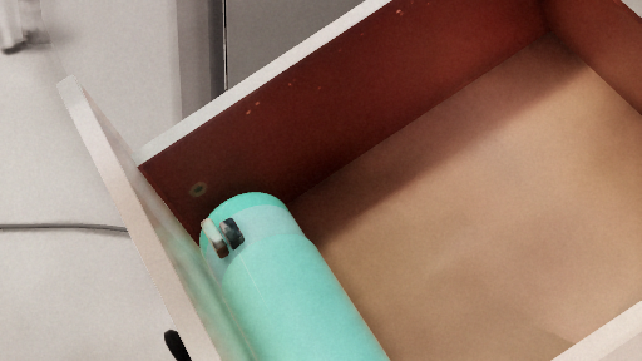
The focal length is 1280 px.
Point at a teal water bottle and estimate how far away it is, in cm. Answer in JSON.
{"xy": [280, 292], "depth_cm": 72.6}
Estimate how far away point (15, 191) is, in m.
1.531
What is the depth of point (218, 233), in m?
0.768
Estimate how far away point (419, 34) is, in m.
0.817
